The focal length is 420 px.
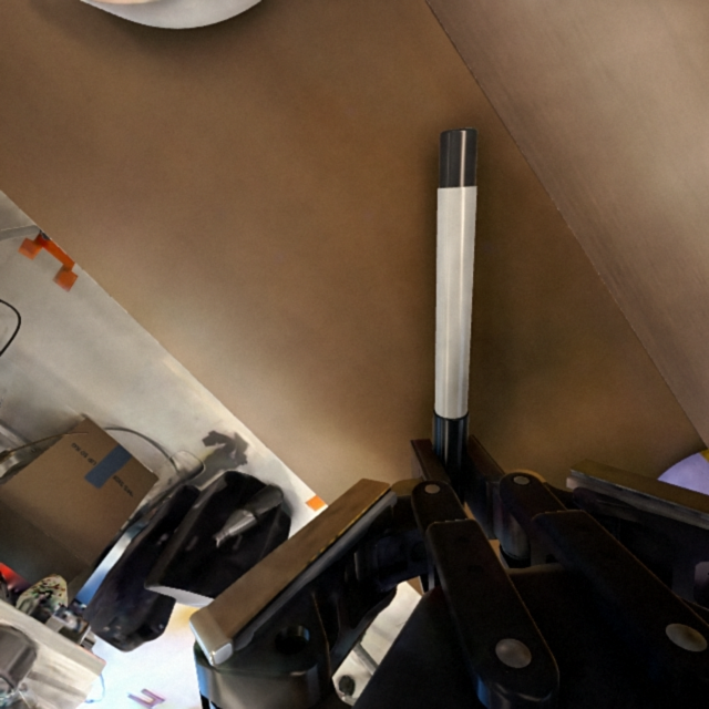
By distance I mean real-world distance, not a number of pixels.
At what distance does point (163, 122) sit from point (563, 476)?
19.9 cm

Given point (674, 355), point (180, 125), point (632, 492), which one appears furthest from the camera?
point (674, 355)

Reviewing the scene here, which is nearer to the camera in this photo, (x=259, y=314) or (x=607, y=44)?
(x=259, y=314)

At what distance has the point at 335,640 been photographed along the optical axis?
94 mm

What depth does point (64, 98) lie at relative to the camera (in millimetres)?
136

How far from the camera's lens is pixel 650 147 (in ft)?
0.74

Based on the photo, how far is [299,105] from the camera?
0.418ft

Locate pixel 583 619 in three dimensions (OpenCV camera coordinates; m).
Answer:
(0.040, 0.047, 0.074)

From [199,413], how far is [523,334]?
124.4 centimetres

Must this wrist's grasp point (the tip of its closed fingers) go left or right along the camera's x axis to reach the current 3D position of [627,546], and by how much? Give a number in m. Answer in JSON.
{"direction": "right", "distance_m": 0.041}

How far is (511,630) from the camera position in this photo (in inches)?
2.57

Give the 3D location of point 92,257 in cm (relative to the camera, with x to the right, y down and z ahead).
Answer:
(-10.1, -3.7, 16.1)

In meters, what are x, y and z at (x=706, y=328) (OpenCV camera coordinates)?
(0.222, -0.016, 0.265)

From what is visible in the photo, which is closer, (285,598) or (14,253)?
(285,598)

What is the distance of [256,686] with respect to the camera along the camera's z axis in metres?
0.07

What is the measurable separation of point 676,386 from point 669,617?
0.28 metres

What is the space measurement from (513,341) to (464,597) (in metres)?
0.10

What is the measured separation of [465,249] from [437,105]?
0.04 m

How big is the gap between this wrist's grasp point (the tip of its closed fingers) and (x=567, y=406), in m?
0.05

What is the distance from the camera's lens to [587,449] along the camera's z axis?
6.56 inches

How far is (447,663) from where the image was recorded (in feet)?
0.22

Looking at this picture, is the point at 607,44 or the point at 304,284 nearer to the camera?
the point at 304,284

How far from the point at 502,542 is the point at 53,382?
1.52 meters

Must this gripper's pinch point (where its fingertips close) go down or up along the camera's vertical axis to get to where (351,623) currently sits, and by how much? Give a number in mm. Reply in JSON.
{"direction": "down", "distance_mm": 24}

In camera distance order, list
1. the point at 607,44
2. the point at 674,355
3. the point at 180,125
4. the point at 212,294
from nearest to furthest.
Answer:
the point at 180,125
the point at 212,294
the point at 607,44
the point at 674,355

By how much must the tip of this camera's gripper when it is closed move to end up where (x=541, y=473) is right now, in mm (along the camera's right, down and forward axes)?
(44, 8, 10)

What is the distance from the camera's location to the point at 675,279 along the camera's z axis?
0.25 meters
